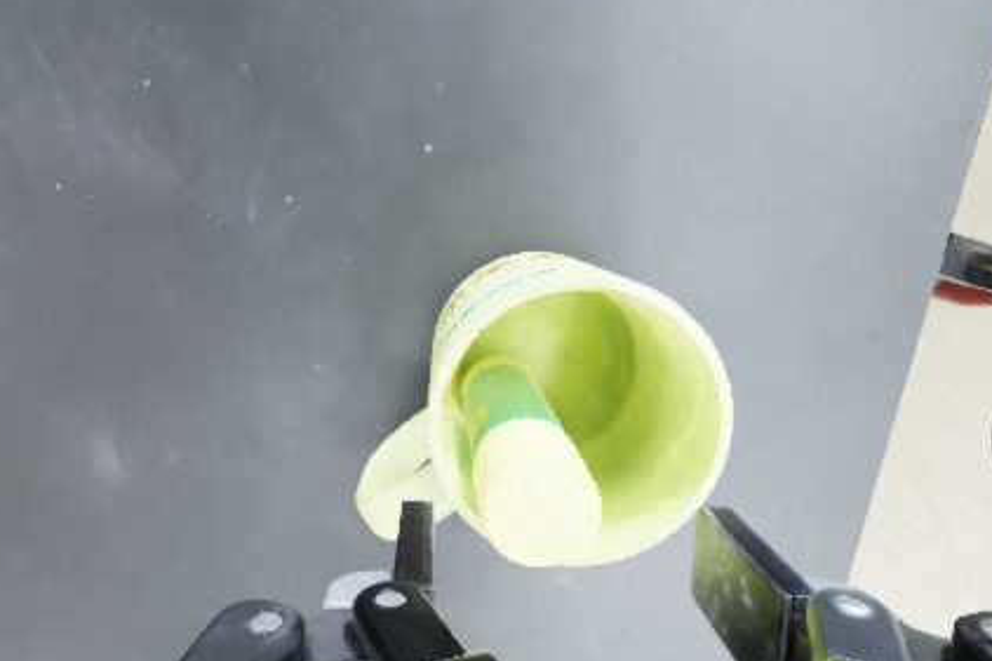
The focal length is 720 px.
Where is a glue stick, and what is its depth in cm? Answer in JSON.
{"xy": [513, 391], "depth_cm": 23.4}
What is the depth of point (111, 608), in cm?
32.0
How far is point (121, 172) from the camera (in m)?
0.290
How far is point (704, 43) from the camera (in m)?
0.276
